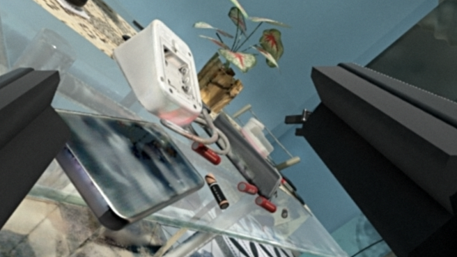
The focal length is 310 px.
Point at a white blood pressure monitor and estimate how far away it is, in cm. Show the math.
Pixel: (173, 92)
Endpoints: (135, 35), (195, 118)
Apparent size = √((195 − 135)² + (118 − 35)²) = 102 px
Real size ≈ 12.8 cm
Depth = focal length × real size / apparent size = 310 × 12.8 / 102 = 38.9 cm
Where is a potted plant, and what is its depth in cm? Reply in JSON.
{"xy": [214, 91], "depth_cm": 80.3}
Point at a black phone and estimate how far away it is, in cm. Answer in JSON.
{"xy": [104, 175], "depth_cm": 17.0}
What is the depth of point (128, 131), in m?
0.24
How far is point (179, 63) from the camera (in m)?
0.42
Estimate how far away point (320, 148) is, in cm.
8.7
